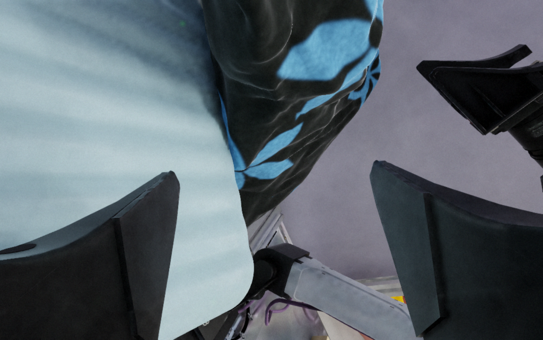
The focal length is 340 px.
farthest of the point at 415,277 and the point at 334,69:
point at 334,69
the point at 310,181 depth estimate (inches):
32.4
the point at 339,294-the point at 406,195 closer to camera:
point at 406,195
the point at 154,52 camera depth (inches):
9.9
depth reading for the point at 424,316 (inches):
4.3
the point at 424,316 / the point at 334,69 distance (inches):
7.1
